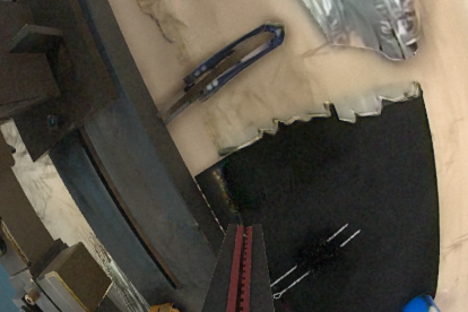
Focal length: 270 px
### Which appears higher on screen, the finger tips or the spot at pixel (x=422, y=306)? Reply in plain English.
In the shot, the finger tips appear higher than the spot at pixel (x=422, y=306).

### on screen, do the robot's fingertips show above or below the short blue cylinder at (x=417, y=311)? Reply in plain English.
In the picture, the robot's fingertips are above the short blue cylinder at (x=417, y=311).

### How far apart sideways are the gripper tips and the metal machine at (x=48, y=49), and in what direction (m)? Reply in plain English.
Measured left/right from the fingertips, the metal machine at (x=48, y=49) sits 0.150 m left.

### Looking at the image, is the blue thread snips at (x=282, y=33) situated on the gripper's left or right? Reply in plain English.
The lateral correction needed for the blue thread snips at (x=282, y=33) is to the right.

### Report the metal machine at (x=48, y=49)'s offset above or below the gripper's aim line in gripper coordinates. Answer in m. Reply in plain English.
In the gripper's own frame, the vertical correction needed to align with the metal machine at (x=48, y=49) is 0.125 m up.

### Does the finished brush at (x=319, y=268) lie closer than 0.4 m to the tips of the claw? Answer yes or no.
yes

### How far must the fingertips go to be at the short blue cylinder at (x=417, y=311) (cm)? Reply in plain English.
Distance from the claw tips to the short blue cylinder at (x=417, y=311) is estimated at 28.8 cm.

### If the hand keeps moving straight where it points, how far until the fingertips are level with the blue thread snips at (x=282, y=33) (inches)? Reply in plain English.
The axial distance from the jaws to the blue thread snips at (x=282, y=33) is 3.9 in.

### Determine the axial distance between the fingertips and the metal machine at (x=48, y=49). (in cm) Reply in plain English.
Moving straight along its axis, the tool tip reaches the level of the metal machine at (x=48, y=49) after 5.0 cm.

